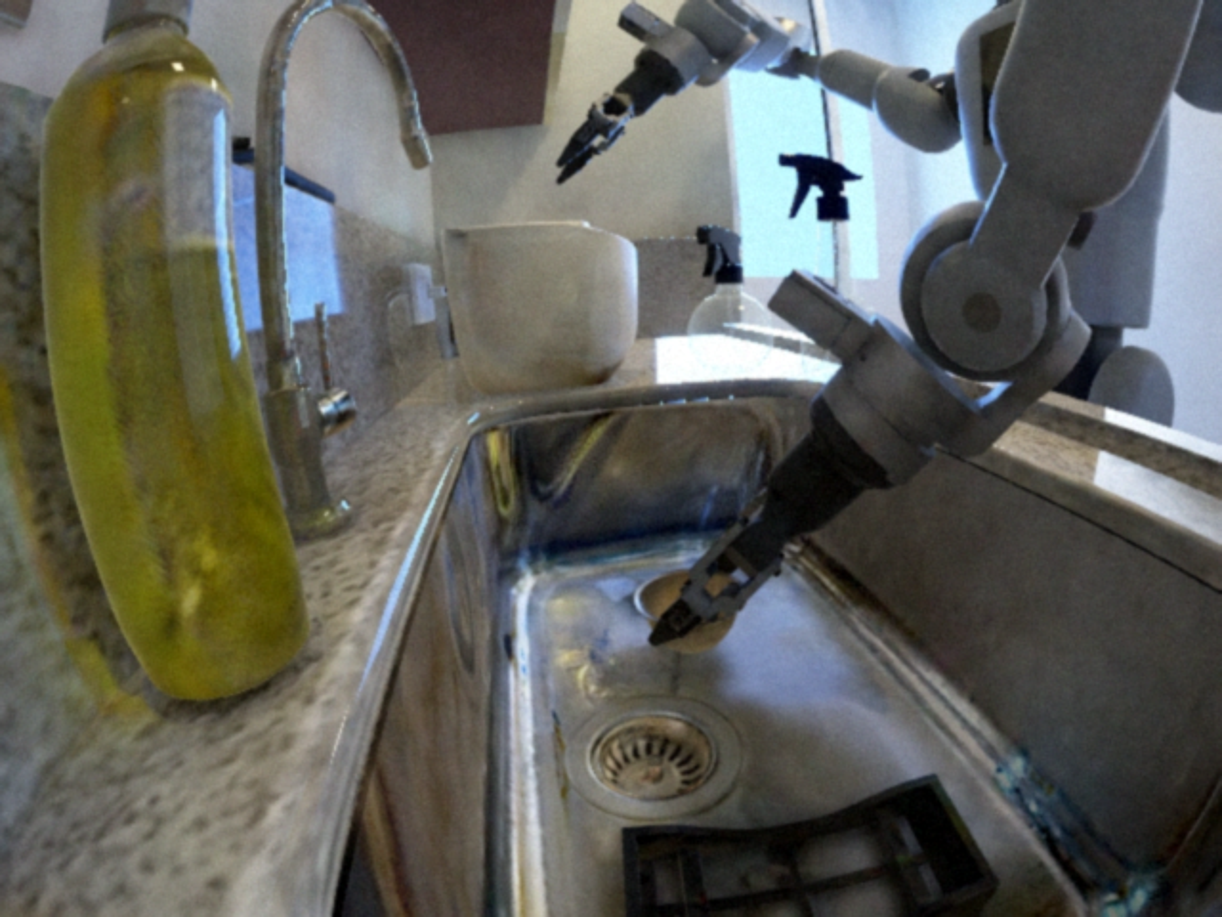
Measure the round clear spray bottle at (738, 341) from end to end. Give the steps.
Physical size ≈ 9.4 cm
Edge pixels: (700, 303), (761, 364)
Apparent size = √((761 - 700)² + (364 - 303)²) = 86 px
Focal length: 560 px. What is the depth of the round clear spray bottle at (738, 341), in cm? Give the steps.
Distance = focal length · physical size / apparent size = 560 · 9.4 / 86 = 61.2 cm
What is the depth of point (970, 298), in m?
0.21
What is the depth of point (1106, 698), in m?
0.20
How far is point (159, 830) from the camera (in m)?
0.08
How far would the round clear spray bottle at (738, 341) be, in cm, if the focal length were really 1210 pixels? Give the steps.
Distance = focal length · physical size / apparent size = 1210 · 9.4 / 86 = 132.3 cm
